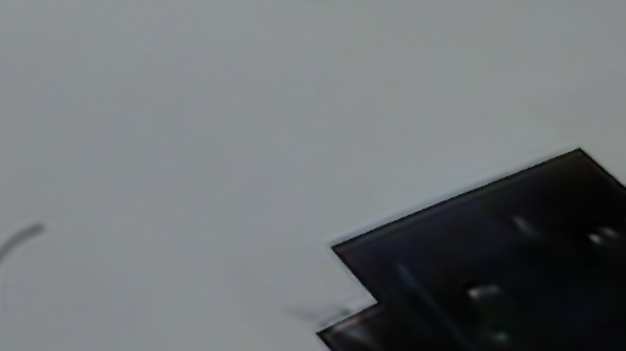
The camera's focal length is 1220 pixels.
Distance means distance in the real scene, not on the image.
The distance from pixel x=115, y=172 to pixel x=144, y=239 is 31 mm.
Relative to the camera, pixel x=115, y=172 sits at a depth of 368 mm.
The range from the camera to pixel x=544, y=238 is 363 mm.
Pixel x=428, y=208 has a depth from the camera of 369 mm.
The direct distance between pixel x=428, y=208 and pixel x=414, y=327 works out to 51 mm.
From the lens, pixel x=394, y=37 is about 441 mm away.
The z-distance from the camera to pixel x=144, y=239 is 346 mm.
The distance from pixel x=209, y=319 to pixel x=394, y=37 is 156 mm.
